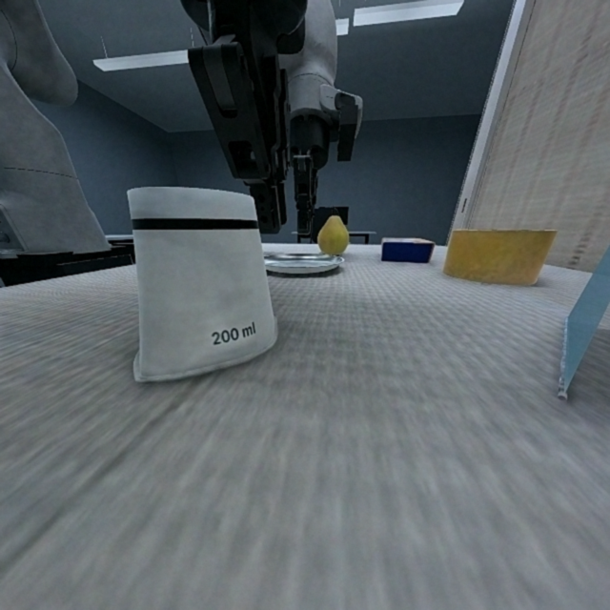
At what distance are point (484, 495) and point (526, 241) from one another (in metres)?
0.26

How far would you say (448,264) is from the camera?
265 millimetres

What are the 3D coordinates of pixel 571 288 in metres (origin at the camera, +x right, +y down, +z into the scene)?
(0.279, -0.017, 0.210)

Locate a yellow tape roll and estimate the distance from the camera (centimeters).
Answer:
[481, 250], 22.4 centimeters

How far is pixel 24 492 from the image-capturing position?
0.05 metres

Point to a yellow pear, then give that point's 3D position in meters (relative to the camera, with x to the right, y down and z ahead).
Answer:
(327,240), at (0.049, -0.140, 0.438)

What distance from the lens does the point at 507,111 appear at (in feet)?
1.63

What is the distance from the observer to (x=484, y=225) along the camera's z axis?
0.56 metres

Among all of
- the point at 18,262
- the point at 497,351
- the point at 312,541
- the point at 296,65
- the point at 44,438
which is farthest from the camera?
the point at 18,262

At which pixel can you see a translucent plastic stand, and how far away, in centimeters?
[599, 313], 7.0 centimeters

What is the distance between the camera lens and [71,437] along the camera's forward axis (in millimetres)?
61

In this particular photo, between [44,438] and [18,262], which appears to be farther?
[18,262]

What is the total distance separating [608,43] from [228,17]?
25.47 inches

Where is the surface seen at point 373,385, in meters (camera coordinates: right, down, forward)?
(0.028, 0.033, 0.082)

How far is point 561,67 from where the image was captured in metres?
0.39

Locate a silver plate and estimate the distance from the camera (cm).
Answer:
(291, 260), 36.4 cm

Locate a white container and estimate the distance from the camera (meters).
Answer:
[189, 260], 0.076 meters

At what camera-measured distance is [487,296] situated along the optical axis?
0.606 feet

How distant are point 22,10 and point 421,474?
2.455ft

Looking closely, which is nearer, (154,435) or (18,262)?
(154,435)

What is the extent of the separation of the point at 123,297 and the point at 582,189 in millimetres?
713

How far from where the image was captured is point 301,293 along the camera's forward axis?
0.20 m
